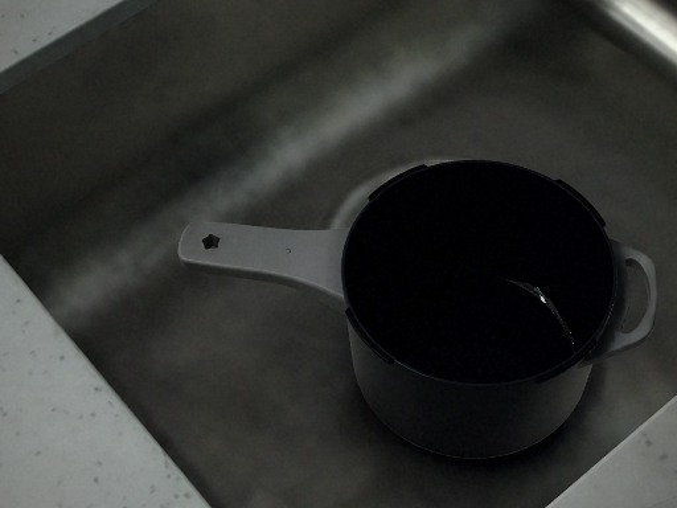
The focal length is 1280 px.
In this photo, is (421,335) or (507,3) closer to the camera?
(421,335)

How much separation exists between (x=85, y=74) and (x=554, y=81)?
0.26 m

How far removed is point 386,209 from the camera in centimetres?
56.4

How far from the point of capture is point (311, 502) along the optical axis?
0.56m

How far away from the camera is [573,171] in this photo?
0.65 metres

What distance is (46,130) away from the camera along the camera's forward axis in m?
0.55

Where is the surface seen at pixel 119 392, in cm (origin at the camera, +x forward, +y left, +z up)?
(58.7, 10.0, -6.3)

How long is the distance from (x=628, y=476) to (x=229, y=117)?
307mm

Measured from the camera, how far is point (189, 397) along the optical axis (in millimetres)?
585

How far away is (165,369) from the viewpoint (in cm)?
59.4

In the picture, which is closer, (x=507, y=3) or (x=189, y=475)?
(x=189, y=475)

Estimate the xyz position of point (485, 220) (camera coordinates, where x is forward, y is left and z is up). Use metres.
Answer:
(0.592, -0.068, 0.016)

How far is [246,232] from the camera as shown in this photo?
21.69 inches

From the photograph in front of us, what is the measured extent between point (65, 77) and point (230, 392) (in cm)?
16.0

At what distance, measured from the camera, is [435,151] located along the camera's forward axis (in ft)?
2.17

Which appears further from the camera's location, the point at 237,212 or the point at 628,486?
the point at 237,212

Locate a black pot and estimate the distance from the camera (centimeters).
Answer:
[464,371], 58.7 centimeters

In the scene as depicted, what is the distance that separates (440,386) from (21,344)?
16.5 centimetres
